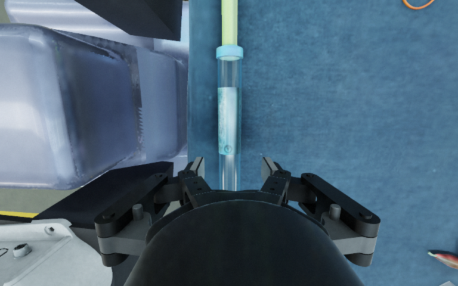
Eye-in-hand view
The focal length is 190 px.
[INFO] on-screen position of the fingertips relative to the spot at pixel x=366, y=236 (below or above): above
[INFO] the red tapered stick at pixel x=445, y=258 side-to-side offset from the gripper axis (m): right: 0.321
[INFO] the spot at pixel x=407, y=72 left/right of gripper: right
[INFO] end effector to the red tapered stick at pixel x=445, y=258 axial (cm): 5.8
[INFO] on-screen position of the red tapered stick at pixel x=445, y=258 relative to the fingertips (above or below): below
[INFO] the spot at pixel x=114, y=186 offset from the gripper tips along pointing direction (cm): 21.6
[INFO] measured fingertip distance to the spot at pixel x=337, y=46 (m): 0.192
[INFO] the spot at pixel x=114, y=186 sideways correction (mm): left: 263
